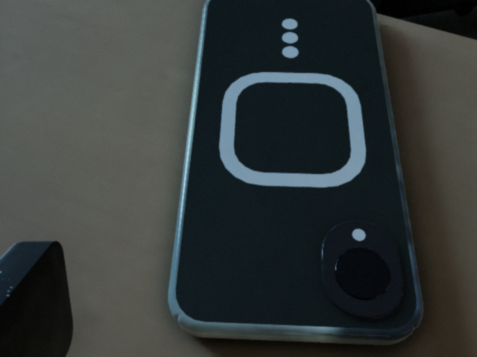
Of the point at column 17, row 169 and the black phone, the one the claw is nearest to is the black phone.
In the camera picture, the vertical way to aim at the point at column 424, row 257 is down.
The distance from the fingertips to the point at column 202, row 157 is 70 mm.
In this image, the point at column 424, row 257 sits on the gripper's right.
